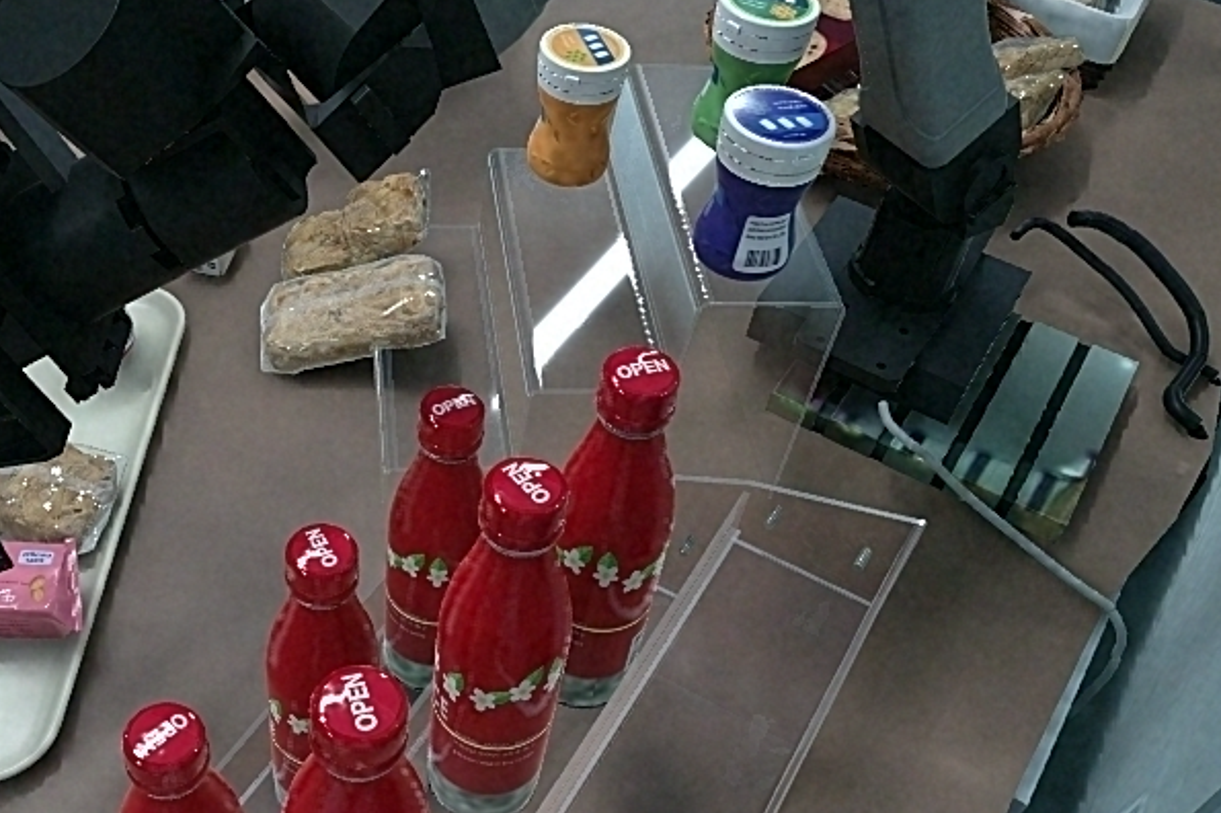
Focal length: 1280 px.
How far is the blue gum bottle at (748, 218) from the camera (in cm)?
64.7
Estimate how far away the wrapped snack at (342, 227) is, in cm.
89.6
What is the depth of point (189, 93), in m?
0.436
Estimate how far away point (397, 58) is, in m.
0.452
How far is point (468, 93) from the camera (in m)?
1.047
